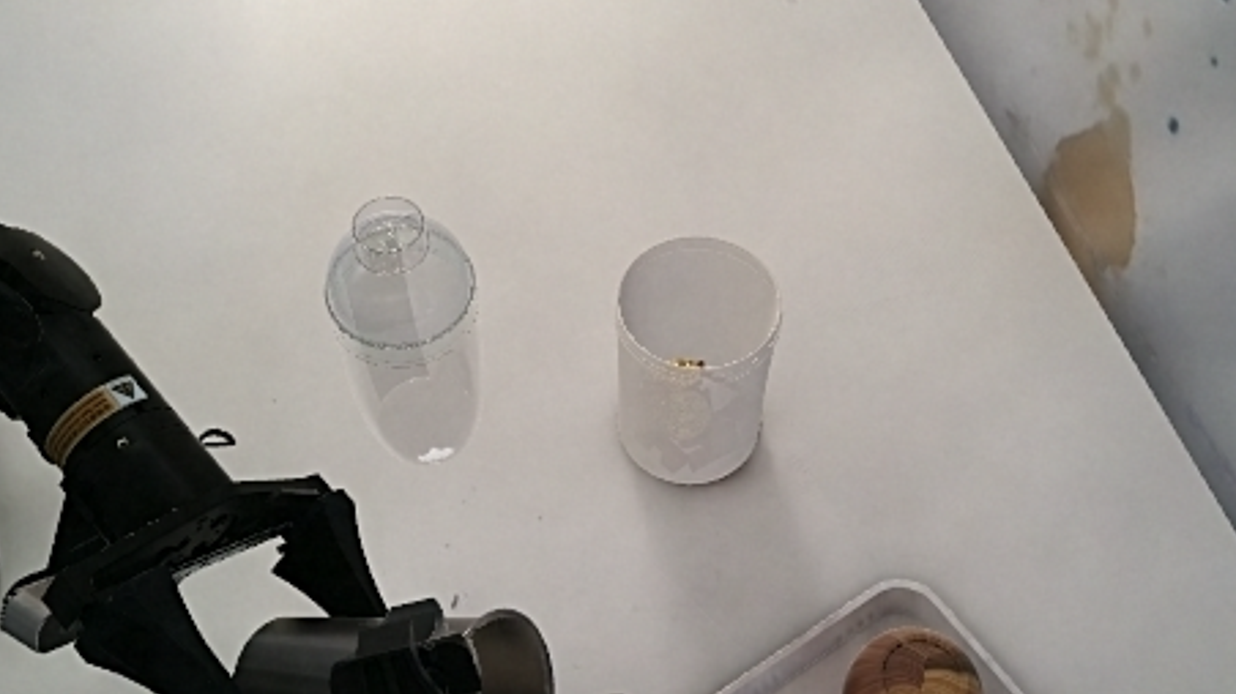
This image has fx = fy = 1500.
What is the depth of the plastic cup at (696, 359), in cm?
88.2
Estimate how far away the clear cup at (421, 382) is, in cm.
90.9
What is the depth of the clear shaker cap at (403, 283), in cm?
82.8
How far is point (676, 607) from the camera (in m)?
0.91
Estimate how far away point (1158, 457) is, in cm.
97.0
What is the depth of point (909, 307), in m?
1.03
